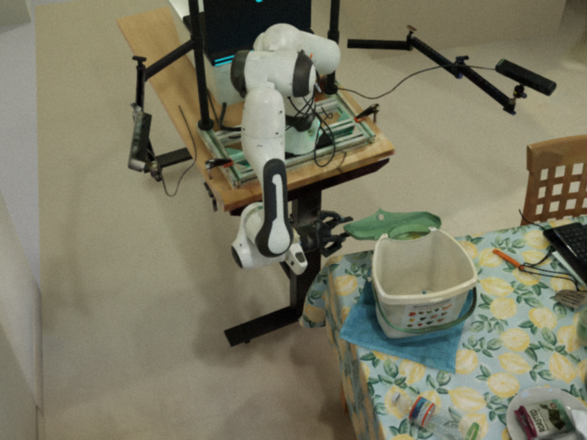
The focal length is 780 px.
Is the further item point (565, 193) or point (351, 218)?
point (565, 193)

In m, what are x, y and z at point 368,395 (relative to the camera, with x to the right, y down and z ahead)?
(0.196, 0.459, 2.035)

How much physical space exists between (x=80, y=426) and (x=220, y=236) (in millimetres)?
1015

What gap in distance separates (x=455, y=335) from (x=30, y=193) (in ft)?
7.347

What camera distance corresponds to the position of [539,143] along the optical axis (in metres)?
2.368

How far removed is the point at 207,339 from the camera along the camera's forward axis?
118.83 inches

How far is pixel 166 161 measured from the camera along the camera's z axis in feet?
11.837

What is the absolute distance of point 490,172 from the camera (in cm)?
367.0

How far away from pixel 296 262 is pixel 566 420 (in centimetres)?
78.2

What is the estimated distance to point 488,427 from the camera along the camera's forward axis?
193.8 cm

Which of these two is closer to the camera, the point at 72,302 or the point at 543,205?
the point at 543,205

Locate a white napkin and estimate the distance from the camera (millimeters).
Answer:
(586, 424), 1914 millimeters

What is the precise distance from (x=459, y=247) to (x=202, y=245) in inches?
60.90

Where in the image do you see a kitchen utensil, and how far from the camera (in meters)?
(563,292), 2.223 meters

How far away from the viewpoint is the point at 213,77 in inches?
101.95

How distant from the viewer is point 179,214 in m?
3.485

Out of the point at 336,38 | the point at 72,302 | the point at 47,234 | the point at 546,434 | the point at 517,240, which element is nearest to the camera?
the point at 546,434

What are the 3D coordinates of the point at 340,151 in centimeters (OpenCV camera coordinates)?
(15.1, -22.1, 251.6)

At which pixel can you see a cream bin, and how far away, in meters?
(431, 268), 2.166 meters

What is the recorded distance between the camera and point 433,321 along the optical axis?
208.1 centimetres
